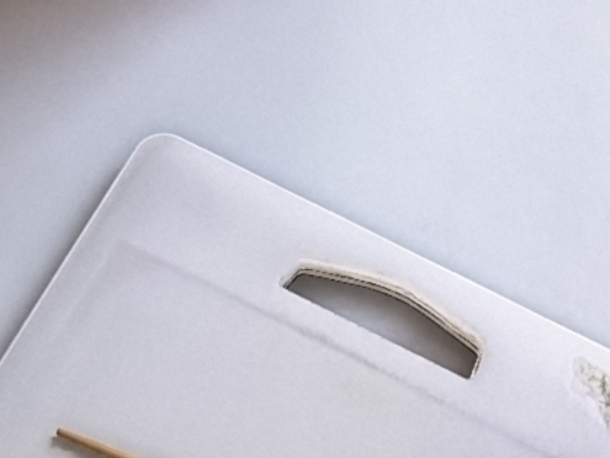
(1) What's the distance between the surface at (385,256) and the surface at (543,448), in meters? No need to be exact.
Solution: 0.12 m.
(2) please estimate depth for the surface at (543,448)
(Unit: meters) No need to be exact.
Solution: 1.04 m.
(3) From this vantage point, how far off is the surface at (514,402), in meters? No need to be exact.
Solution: 1.04 m.
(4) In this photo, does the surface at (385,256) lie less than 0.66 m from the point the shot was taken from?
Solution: No.
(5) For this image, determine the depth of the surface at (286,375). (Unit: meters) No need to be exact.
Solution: 1.04 m.
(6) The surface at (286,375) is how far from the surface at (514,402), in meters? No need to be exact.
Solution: 0.10 m.
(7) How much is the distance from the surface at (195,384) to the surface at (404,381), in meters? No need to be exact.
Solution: 0.09 m.
